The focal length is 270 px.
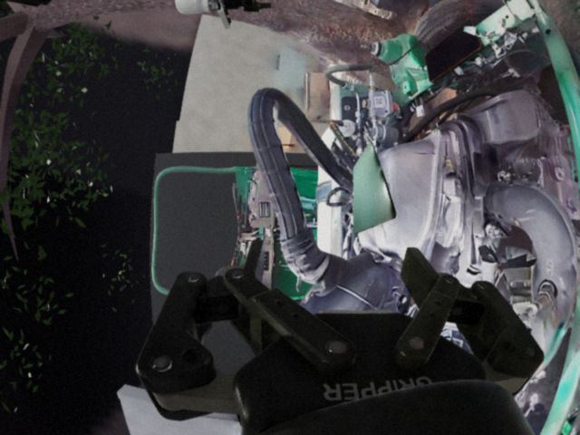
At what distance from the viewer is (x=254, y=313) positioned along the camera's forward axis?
0.09 meters

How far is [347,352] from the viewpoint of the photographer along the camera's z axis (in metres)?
0.07

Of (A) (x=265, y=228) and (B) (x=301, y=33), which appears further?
(A) (x=265, y=228)

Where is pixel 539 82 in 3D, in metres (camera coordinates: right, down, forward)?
(0.770, -0.415, 0.492)

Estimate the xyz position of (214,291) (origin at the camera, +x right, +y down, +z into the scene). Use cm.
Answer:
(-3.2, 3.1, 10.8)

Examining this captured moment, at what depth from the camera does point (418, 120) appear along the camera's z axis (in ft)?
4.45

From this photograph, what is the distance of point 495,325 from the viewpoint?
0.08 metres

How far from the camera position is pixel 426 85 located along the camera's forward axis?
1.583ft

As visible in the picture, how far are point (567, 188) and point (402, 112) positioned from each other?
0.47 metres

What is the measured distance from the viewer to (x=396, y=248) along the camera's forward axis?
10.63 inches

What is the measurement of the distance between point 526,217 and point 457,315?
0.15 metres

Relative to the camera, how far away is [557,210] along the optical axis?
0.491ft

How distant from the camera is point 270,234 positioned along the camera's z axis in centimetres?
212.0

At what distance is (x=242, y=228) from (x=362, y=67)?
5.615ft

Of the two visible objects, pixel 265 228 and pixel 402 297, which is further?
pixel 265 228

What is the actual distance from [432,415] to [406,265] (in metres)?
0.13

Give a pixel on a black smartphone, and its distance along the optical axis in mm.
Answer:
(441,53), 399 mm
